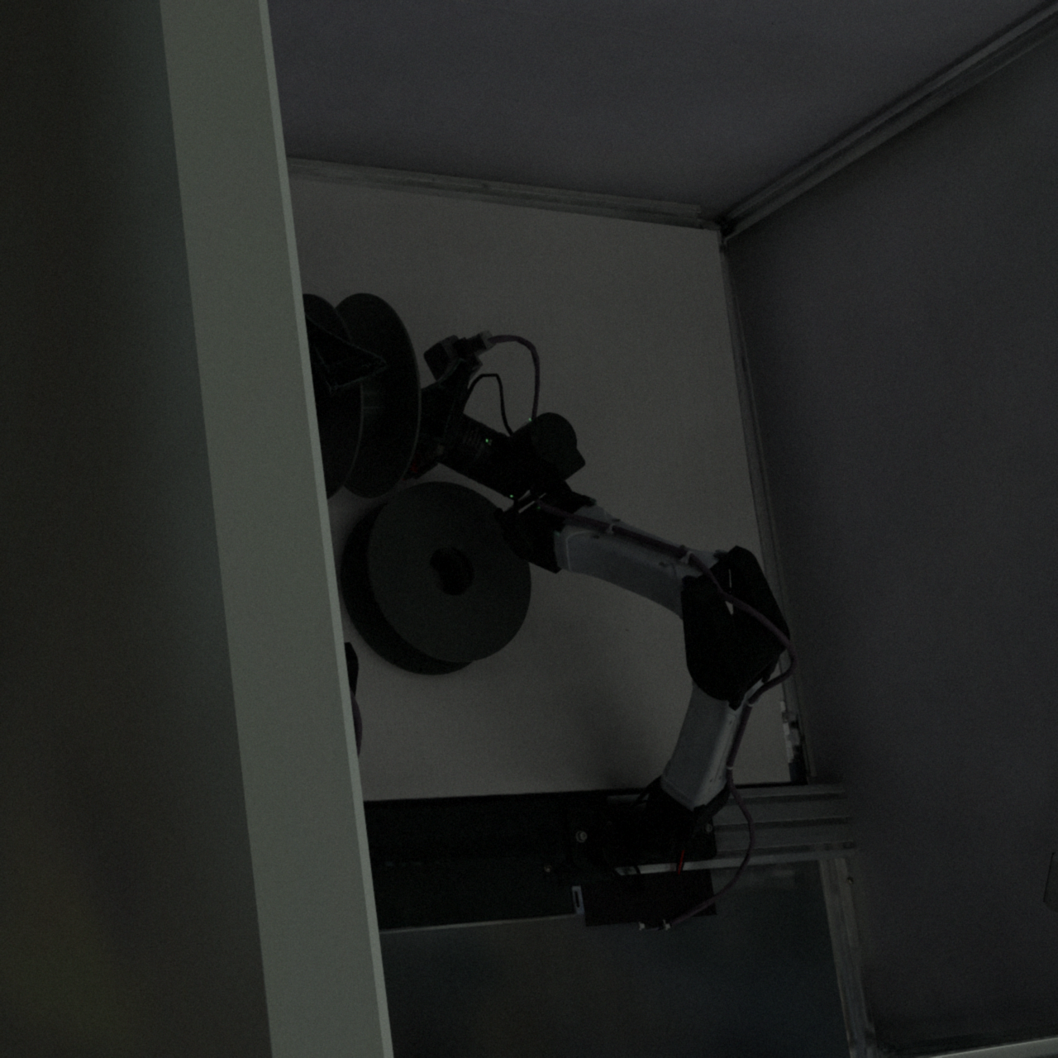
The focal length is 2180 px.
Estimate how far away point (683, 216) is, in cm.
279.8
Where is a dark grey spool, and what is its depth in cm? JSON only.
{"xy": [448, 628], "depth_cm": 232.0}
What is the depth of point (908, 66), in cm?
249.0
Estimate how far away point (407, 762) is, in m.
2.327
